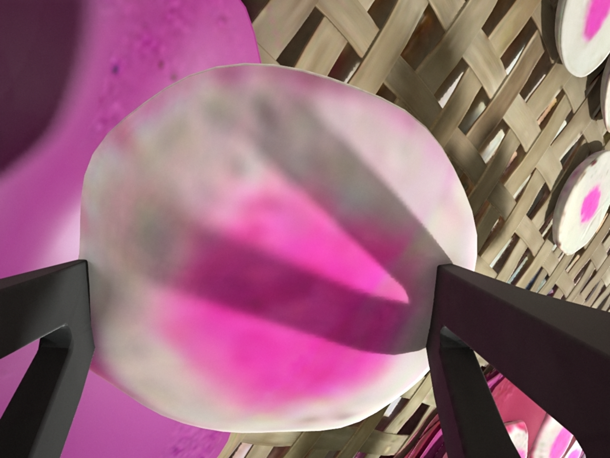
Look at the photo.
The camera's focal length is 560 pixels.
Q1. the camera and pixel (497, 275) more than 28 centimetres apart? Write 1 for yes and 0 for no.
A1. 1

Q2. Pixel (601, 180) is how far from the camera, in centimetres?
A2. 42.7 centimetres

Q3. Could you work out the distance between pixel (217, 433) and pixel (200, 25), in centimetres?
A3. 19.2 centimetres

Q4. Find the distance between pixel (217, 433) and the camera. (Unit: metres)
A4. 0.277 metres

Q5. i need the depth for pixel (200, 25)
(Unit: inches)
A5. 7.3 inches

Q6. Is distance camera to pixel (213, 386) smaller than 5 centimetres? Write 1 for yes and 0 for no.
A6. 0

